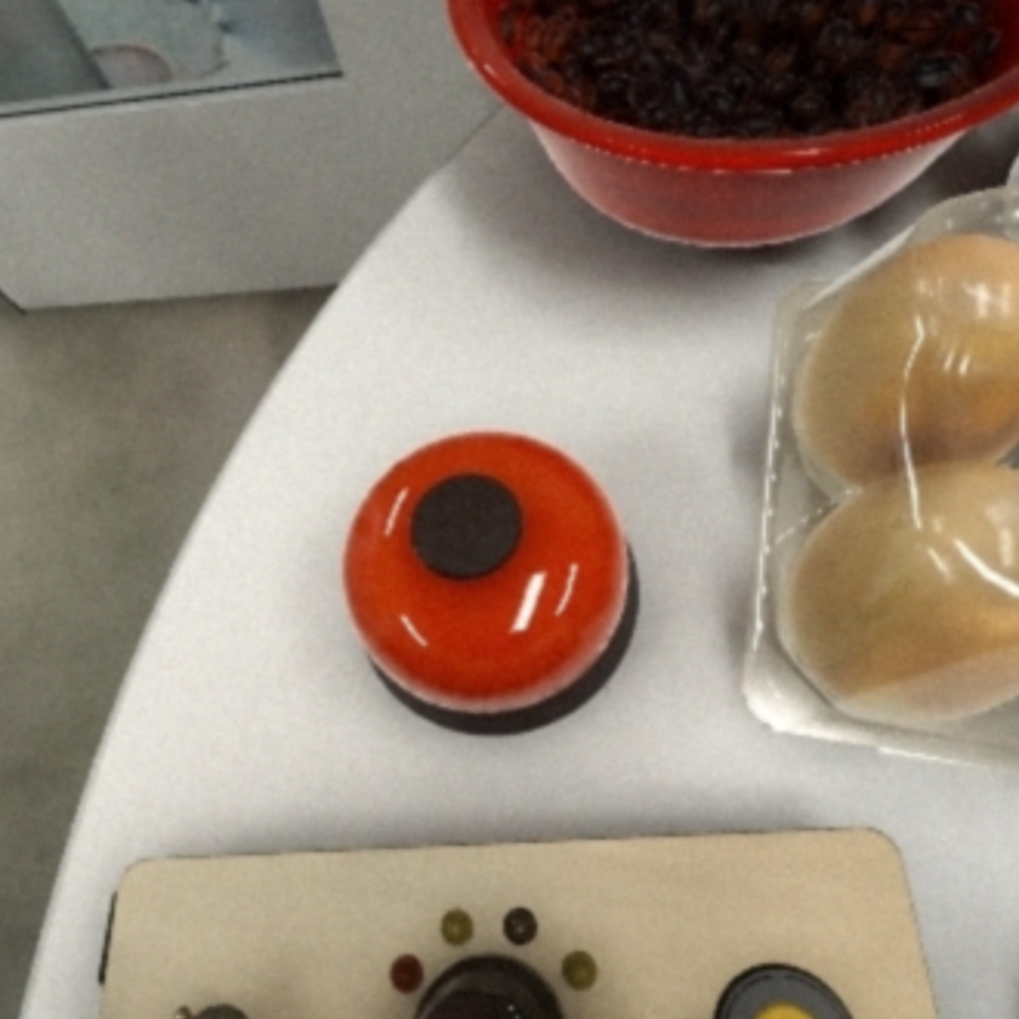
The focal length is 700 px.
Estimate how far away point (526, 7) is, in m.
0.204
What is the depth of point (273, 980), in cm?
13.1
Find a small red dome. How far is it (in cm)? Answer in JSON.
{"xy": [511, 616], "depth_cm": 13.9}
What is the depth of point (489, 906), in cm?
13.0
